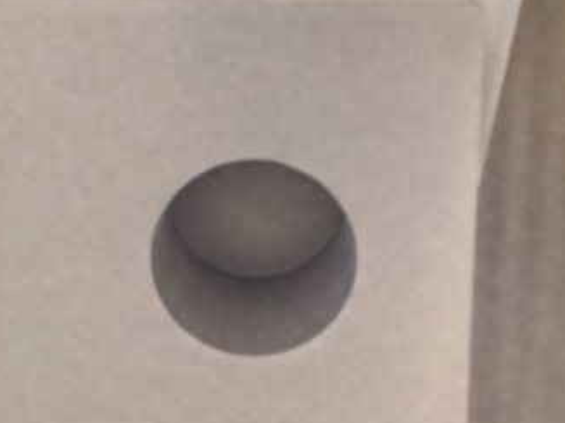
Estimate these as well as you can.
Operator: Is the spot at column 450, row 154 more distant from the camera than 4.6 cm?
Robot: Yes.
